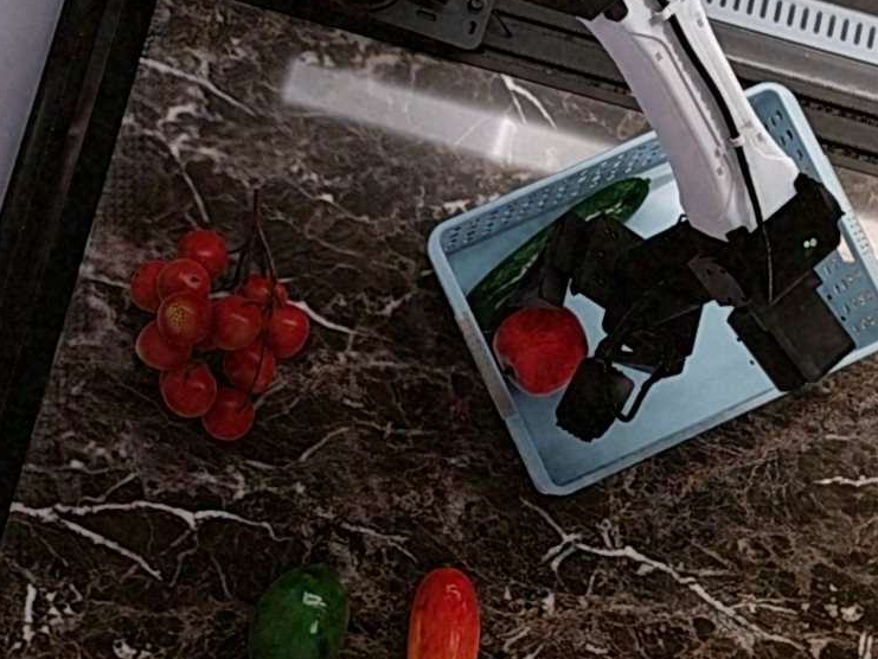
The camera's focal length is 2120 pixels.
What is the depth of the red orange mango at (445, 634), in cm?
149.3
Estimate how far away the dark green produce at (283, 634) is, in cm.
143.9
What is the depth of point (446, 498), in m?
1.540
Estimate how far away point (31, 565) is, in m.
1.493
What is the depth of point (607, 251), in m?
1.440
